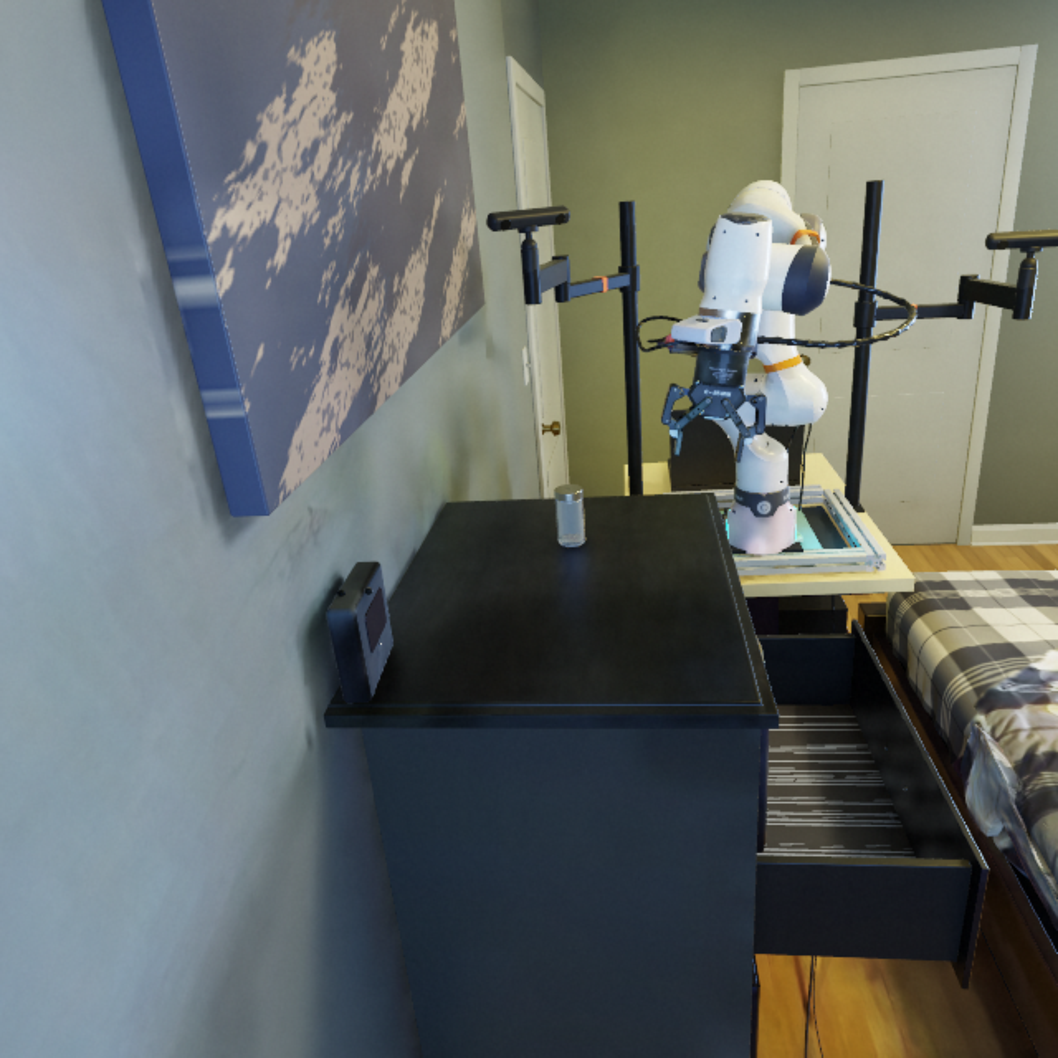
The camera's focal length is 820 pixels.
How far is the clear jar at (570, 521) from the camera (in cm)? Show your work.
Actual size ~ 7.2 cm
Endpoints: (569, 502), (572, 546)
Size in pixels = sqrt((572 - 569)**2 + (546 - 502)**2) = 44 px
Distance = focal length * actual size / size in pixels = 820 * 7.2 / 44 = 134.2 cm
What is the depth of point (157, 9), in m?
0.571
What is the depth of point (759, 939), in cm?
104.7
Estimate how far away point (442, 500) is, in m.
1.492
